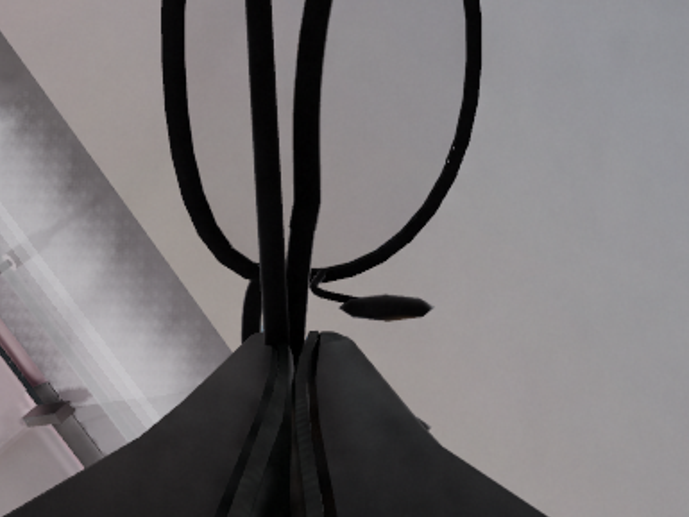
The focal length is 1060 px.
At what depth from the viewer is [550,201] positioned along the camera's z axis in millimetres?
222

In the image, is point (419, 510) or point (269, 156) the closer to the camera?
point (419, 510)

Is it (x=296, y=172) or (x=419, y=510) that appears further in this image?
(x=296, y=172)

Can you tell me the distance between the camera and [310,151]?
0.098m

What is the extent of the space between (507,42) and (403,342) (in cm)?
9.4

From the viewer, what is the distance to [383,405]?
7.9cm

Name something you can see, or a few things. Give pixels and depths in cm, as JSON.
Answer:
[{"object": "spectacles", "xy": [315, 72], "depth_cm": 9.9}]

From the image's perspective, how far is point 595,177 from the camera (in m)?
0.212

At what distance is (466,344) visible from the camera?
0.260 metres

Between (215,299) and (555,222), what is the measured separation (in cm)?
12.0

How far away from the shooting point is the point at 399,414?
0.077 metres

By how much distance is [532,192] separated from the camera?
22.3 cm

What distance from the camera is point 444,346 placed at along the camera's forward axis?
265mm

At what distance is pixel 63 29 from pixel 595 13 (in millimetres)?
151

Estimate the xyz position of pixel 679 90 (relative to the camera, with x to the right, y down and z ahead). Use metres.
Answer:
(0.061, -0.030, 0.192)

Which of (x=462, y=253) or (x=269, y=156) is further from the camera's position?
(x=462, y=253)

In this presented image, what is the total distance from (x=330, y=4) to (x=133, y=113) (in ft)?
0.632

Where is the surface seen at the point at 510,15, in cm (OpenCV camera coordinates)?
(3.2, -4.7, 20.2)
